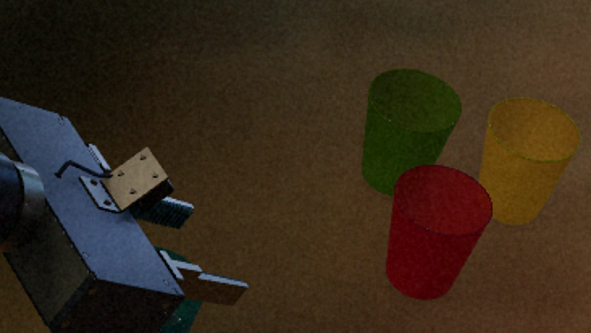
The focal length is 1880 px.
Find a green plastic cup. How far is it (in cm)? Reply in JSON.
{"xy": [415, 112], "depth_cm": 151.0}
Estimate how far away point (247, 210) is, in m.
1.45
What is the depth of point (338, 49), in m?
1.63
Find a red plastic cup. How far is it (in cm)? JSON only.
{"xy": [440, 225], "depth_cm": 143.6}
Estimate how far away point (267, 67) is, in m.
1.59
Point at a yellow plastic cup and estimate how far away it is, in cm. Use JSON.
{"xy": [544, 149], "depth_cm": 151.0}
